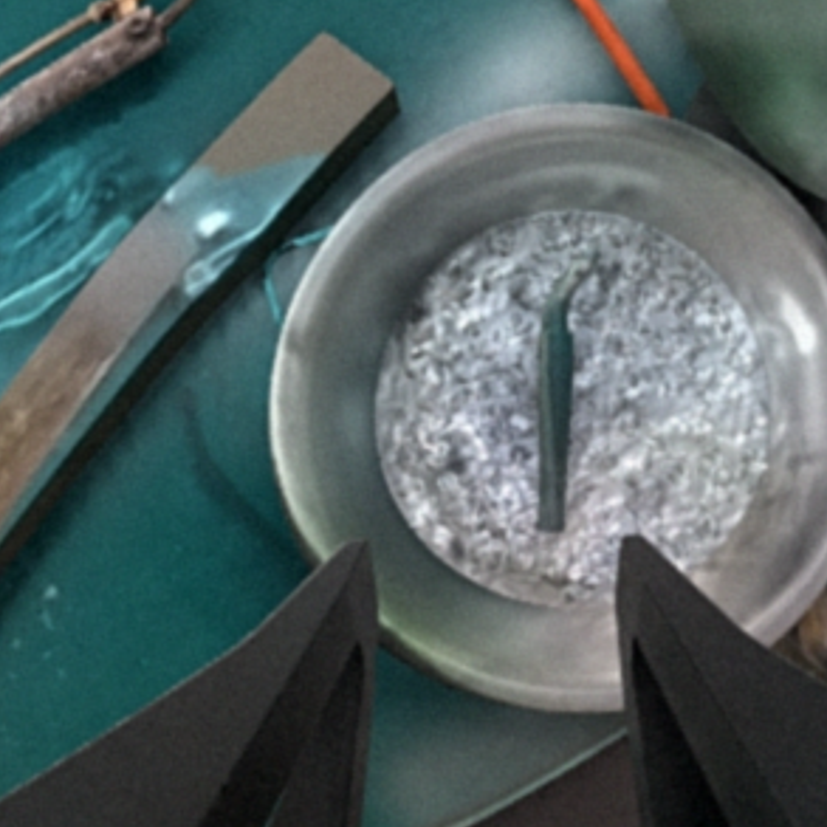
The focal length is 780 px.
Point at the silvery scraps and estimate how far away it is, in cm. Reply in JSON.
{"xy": [464, 385], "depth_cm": 18.4}
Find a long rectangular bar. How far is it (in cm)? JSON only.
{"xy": [29, 444], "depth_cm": 17.4}
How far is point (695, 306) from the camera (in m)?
0.190
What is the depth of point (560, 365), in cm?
17.7
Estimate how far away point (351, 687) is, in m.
0.093
